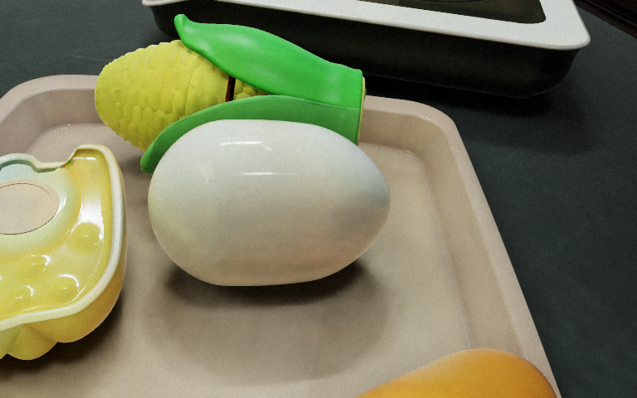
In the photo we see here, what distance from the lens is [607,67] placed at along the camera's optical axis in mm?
299

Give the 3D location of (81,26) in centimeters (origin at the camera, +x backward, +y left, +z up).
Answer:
(-28.6, 11.1, 8.0)

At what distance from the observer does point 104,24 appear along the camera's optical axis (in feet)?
0.96

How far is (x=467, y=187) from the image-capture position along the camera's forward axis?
6.85 inches

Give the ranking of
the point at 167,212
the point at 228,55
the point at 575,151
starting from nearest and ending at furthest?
the point at 167,212, the point at 228,55, the point at 575,151

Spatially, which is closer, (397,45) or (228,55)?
(228,55)

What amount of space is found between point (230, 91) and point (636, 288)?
0.12 m

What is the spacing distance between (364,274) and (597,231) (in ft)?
0.26

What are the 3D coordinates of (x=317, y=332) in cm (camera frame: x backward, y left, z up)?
(-14.0, 0.0, -3.1)

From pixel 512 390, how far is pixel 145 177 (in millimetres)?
128

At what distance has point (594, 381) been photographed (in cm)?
13.8

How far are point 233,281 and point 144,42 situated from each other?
0.18 metres

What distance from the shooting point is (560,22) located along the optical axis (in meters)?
0.24

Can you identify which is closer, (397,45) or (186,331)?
(186,331)

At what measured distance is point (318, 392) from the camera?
12.6 cm

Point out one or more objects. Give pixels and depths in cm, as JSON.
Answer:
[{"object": "white toy egg", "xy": [259, 231], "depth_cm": 12.7}]

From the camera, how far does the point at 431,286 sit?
156 mm

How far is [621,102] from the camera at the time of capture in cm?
26.6
